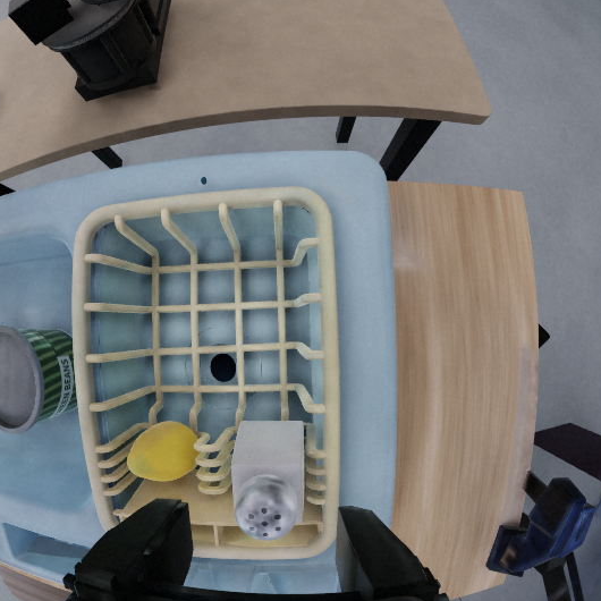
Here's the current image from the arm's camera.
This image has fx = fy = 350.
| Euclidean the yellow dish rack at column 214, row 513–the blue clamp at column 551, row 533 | 24.4 cm |
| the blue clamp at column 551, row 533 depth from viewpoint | 16.8 cm |
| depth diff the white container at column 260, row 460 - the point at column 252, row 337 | -7.9 cm |
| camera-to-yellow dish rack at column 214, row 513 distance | 14.9 cm |
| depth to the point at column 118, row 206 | 14.9 cm |
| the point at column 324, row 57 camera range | 31.0 cm |
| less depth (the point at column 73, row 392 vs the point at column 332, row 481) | the point at column 332, row 481 |
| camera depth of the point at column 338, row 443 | 14.6 cm |
